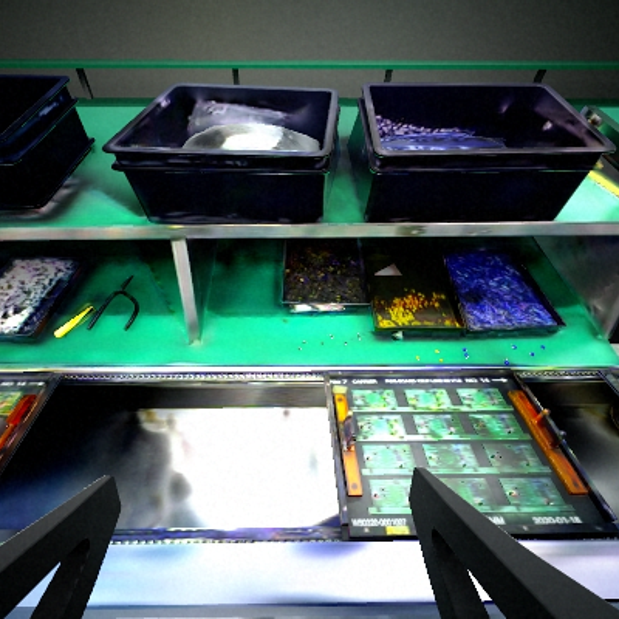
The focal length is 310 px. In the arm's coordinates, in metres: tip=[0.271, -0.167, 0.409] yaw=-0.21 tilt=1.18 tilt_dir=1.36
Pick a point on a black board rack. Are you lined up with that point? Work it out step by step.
Black board rack: pixel (339, 386)
Spot straight below the gripper: (279, 602)
Offset right in the image ~ 0.093 m
Offset up in the image ~ 0.258 m
Image right, in the arm's axes = (cos(yaw), sin(yaw)) = (cos(-0.21), sin(-0.21)) = (0.978, -0.208)
Image up, in the arm's axes = (-sin(yaw), cos(yaw)) = (0.208, 0.978)
Move = offset right * image right + offset up * image up = 0.093 * (0.978, -0.208) + 0.258 * (0.208, 0.978) = (0.145, 0.233) m
Goal = tip + move = (0.271, -0.167) + (0.145, 0.233) = (0.416, 0.066) m
Length of the move = sqrt(0.145**2 + 0.233**2) = 0.274 m
Lined up (within 0.02 m)? 0.274 >= 0.02, so no
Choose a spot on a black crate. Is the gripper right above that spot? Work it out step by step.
Black crate: pixel (302, 198)
Spot straight below the gripper: (279, 602)
Offset right in the image ~ 0.029 m
Offset up in the image ~ 0.403 m
Image right, in the arm's axes = (cos(yaw), sin(yaw)) = (cos(-0.21), sin(-0.21)) = (0.978, -0.208)
Image up, in the arm's axes = (-sin(yaw), cos(yaw)) = (0.208, 0.978)
Move = offset right * image right + offset up * image up = 0.029 * (0.978, -0.208) + 0.403 * (0.208, 0.978) = (0.112, 0.388) m
Goal = tip + move = (0.271, -0.167) + (0.112, 0.388) = (0.383, 0.221) m
Length of the move = sqrt(0.112**2 + 0.388**2) = 0.404 m
Lined up (within 0.02 m)? 0.404 >= 0.02, so no
